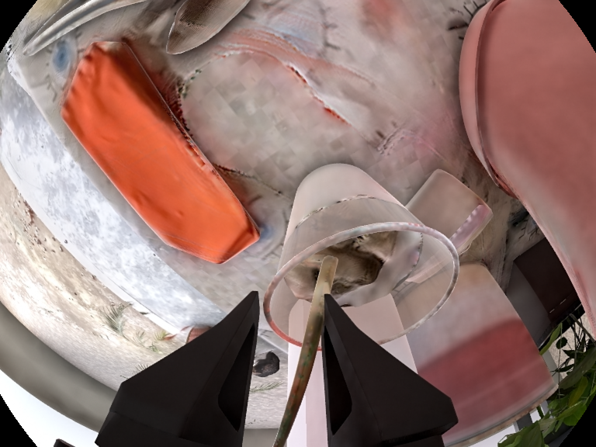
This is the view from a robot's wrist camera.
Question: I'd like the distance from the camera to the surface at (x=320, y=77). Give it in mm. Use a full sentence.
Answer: The photo places the surface at (x=320, y=77) at a depth of 134 millimeters.

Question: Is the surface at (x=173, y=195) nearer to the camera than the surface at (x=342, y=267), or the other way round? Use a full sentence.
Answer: Of the surface at (x=342, y=267) and the surface at (x=173, y=195), the shallower in depth is the surface at (x=342, y=267).

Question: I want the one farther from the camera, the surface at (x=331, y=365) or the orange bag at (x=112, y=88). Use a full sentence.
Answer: Of the pair the surface at (x=331, y=365) and the orange bag at (x=112, y=88), the one farther out is the orange bag at (x=112, y=88).

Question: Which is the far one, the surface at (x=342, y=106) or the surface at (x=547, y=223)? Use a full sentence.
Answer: Measured from the camera, the farther of the surface at (x=342, y=106) and the surface at (x=547, y=223) is the surface at (x=342, y=106).

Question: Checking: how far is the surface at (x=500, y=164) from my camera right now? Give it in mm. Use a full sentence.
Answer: The distance between the lens and the surface at (x=500, y=164) is 118 millimeters.

